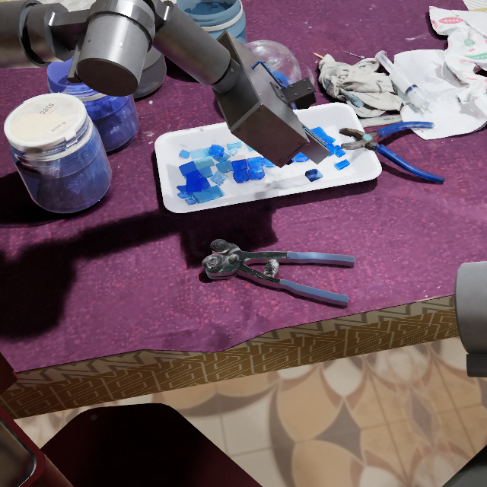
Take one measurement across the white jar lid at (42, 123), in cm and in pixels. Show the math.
True size ≈ 9.8 cm
Endpoints: (5, 133), (87, 113)
Apparent size = √((87 - 5)² + (133 - 113)²) = 84 px
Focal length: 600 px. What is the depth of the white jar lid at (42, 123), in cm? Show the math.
Depth = focal length · true size / apparent size = 600 · 9.8 / 84 = 70.0 cm
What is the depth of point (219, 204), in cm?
73.4
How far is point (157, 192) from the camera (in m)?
0.786
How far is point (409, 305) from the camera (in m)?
0.661
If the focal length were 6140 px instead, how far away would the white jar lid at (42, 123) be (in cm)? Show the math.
Depth = focal length · true size / apparent size = 6140 · 9.8 / 84 = 716.3 cm
